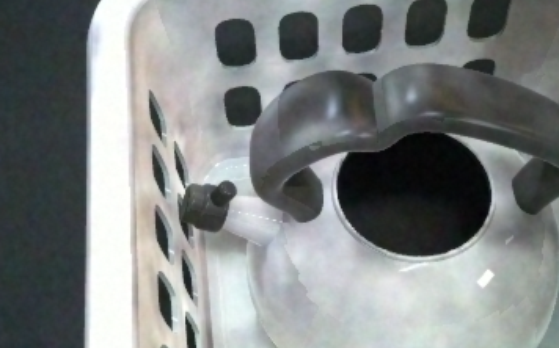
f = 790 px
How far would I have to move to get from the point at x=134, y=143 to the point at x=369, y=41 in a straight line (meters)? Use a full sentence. The direct distance between the point at x=134, y=143 and the point at x=369, y=41 works out to 0.194 meters.
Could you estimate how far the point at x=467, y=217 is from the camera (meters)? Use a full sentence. The z-distance from the camera to the point at x=467, y=217 is 0.330 meters.
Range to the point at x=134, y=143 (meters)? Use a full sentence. The z-distance from the camera to the point at x=134, y=143 is 0.246 meters.
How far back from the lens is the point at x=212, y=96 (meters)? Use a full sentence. In this image, the depth of the point at x=212, y=96 is roughly 0.330 meters.
